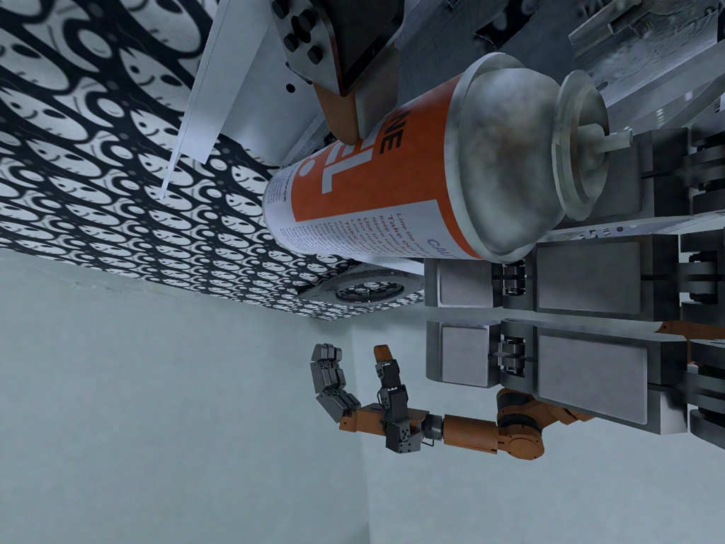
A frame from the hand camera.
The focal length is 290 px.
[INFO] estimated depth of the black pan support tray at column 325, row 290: 50 cm
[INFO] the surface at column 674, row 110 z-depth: 22 cm
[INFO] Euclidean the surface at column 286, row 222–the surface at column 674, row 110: 30 cm
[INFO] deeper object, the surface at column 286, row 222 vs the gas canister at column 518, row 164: the surface at column 286, row 222
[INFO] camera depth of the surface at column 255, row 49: 10 cm
